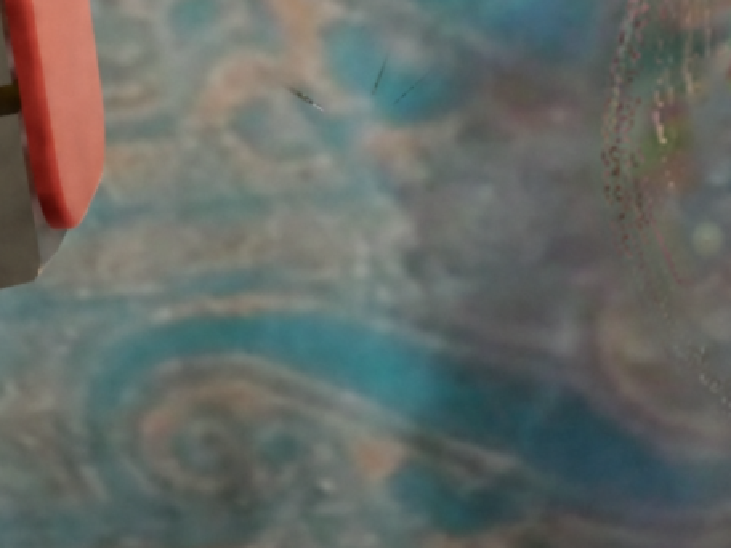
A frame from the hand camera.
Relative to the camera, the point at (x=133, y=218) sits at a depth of 26.9 centimeters.
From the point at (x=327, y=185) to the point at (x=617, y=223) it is 5.7 centimeters.
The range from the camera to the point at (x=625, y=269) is 26.9 centimeters.
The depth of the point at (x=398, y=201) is 26.5 centimeters.
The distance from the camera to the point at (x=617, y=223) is 26.5 centimeters.
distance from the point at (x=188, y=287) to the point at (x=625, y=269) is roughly 8.8 centimeters
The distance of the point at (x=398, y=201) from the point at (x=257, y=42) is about 4.1 centimeters.
